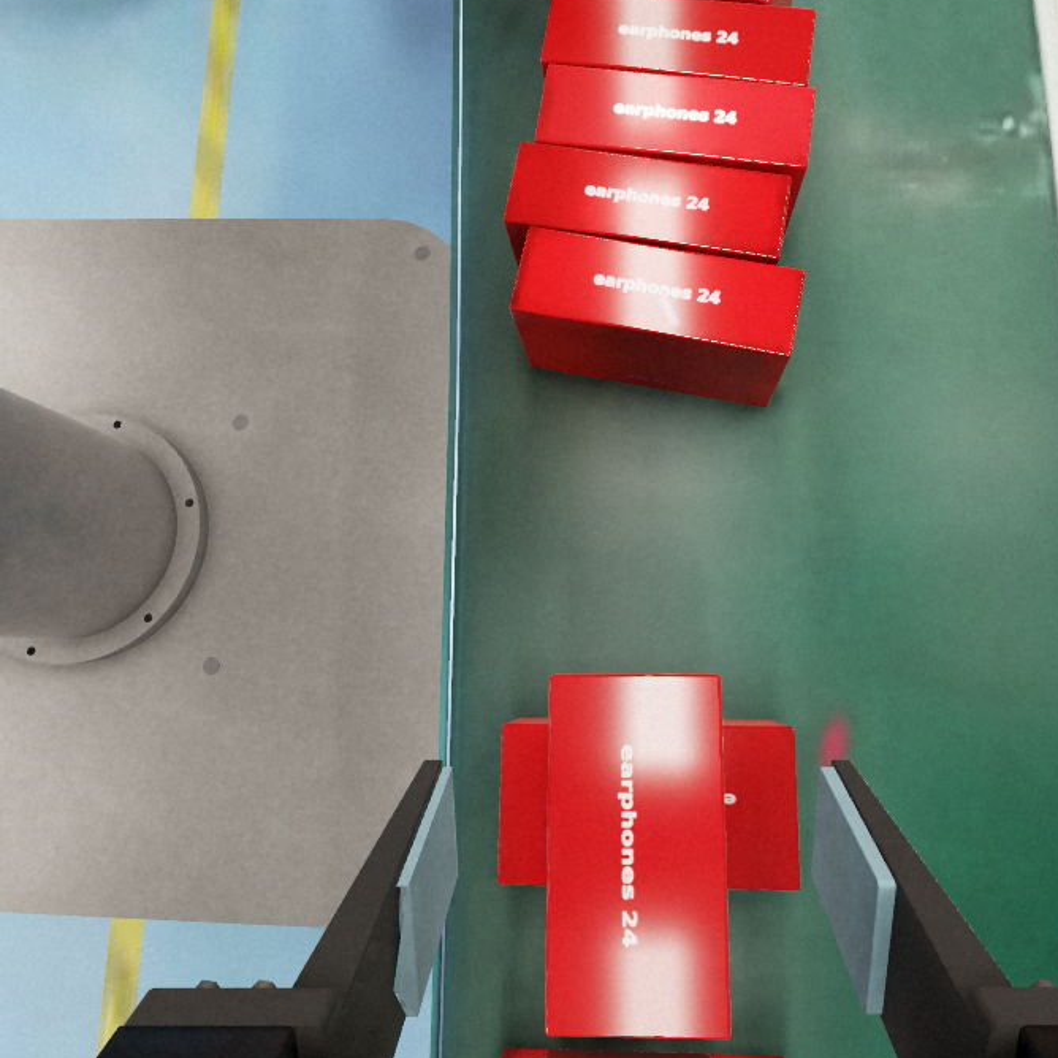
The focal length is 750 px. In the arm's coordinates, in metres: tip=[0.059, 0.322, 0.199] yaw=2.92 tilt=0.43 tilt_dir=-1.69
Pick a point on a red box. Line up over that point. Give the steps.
Red box: at (637, 327)
Spot straight below the gripper: (639, 764)
Error right in the image ≈ 0.000 m
Error up in the image ≈ 0.177 m
Image right, in the arm's axes = (cos(yaw), sin(yaw)) = (cos(2.92), sin(2.92)) = (-0.976, 0.220)
Image up, in the arm's axes = (-sin(yaw), cos(yaw)) = (-0.220, -0.976)
Move = error right · image right + error up · image up = 0.000 · (-0.976, 0.220) + 0.177 · (-0.220, -0.976) = (-0.039, -0.173) m
Goal = tip + move = (0.059, 0.322) + (-0.039, -0.173) = (0.020, 0.149) m
Length of the move = √((-0.039)² + (-0.173)²) = 0.177 m
Lined up before the move (within 0.02 m)? 0.177 ≥ 0.02, so no
